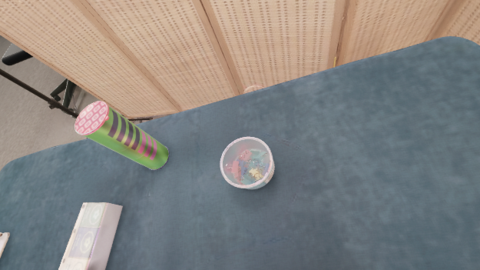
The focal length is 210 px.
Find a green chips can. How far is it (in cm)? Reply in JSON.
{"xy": [120, 138], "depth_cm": 39.9}
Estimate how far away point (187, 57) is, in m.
1.025
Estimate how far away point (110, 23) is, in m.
0.913
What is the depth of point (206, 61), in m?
1.034
